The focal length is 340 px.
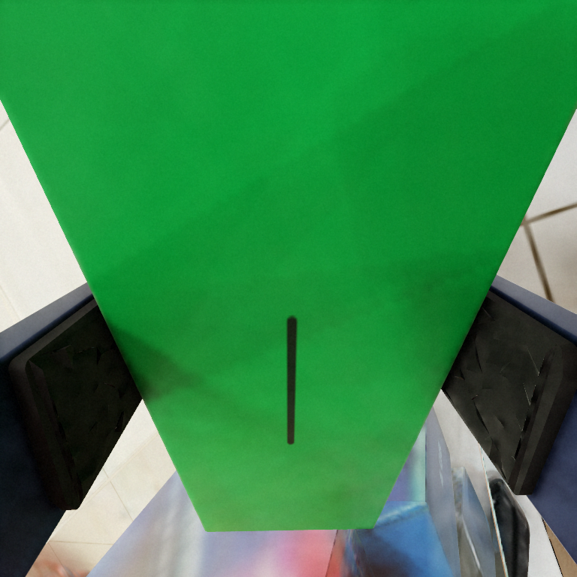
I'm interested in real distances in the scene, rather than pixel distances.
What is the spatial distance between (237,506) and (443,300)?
0.10 meters

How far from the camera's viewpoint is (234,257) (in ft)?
0.16

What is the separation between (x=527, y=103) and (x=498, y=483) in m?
0.32

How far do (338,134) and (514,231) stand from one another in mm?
28

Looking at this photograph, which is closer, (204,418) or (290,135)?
(290,135)

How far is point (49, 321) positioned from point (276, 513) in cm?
9.8

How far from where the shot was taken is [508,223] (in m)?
0.04

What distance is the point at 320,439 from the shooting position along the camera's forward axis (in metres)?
0.08

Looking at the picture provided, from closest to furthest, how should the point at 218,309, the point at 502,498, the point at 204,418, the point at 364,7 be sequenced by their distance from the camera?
the point at 364,7, the point at 218,309, the point at 204,418, the point at 502,498

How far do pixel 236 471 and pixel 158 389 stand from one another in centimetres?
3.9

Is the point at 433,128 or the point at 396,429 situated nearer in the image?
the point at 433,128

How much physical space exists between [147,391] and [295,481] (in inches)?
2.12

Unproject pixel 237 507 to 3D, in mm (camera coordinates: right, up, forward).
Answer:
(-16, -70, 107)

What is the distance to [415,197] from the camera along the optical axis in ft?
0.14

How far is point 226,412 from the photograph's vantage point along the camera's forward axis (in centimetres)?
7.3

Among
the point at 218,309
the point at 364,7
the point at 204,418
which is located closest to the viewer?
the point at 364,7

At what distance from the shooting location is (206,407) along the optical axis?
7.1 cm

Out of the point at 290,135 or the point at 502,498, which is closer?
the point at 290,135

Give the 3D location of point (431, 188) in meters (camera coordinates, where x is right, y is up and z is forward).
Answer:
(0.018, 0.012, 0.042)

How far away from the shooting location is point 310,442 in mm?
81

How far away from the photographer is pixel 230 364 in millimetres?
62

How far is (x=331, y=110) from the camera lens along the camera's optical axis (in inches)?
1.42

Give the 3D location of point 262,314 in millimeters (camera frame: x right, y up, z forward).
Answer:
(-4, -4, 54)
